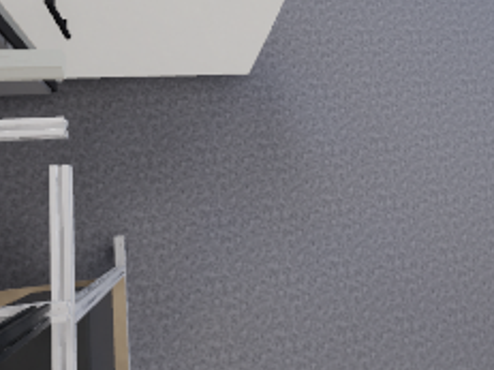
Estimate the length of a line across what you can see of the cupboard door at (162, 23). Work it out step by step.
True span ≈ 45.6 cm
Edges: (13, 18), (271, 27)
Apparent span = √((271 - 13)² + (27 - 18)²) = 258 px
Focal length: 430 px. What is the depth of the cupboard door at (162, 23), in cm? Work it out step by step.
Depth = focal length × true span / apparent span = 430 × 45.6 / 258 = 76.0 cm
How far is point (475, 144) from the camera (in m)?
1.272
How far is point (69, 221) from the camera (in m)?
0.474
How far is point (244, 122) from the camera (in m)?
1.136
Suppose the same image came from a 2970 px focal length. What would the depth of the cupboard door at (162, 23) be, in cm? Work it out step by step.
Depth = focal length × true span / apparent span = 2970 × 45.6 / 258 = 524.9 cm
